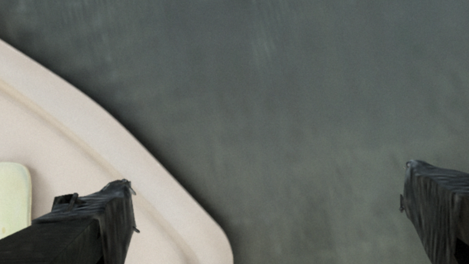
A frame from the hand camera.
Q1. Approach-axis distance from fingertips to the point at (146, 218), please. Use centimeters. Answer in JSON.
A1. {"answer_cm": 4.7}

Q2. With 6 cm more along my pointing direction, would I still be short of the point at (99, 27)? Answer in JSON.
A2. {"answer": true}

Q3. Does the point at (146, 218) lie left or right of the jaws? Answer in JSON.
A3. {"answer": "left"}

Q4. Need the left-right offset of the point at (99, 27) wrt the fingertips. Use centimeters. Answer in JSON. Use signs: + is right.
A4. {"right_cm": -5.3}

